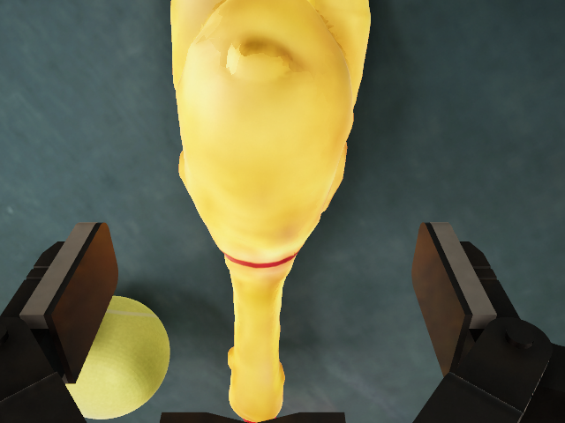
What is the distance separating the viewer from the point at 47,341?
0.102 metres

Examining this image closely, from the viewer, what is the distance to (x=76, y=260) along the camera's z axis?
0.116 metres

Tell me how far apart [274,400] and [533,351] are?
21.4 cm

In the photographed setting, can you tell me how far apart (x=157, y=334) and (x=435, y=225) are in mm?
185

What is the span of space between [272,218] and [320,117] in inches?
1.85

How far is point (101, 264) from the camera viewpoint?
0.129 meters

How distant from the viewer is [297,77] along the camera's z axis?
0.155 m

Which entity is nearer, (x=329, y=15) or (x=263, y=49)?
(x=263, y=49)

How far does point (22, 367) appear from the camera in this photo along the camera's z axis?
88mm

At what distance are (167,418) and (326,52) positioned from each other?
0.414ft

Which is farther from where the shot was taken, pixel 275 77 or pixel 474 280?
pixel 275 77

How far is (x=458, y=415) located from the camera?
0.245ft

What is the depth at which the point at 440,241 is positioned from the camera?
0.401 feet

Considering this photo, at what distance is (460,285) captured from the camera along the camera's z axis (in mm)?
109

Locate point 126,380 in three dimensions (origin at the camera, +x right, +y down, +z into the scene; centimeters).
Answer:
(-7.8, 8.5, 24.6)

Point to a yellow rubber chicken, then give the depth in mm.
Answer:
(282, 82), 153 mm

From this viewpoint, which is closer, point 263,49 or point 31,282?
point 31,282

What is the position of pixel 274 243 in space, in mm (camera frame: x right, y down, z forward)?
(-3, 13, 205)
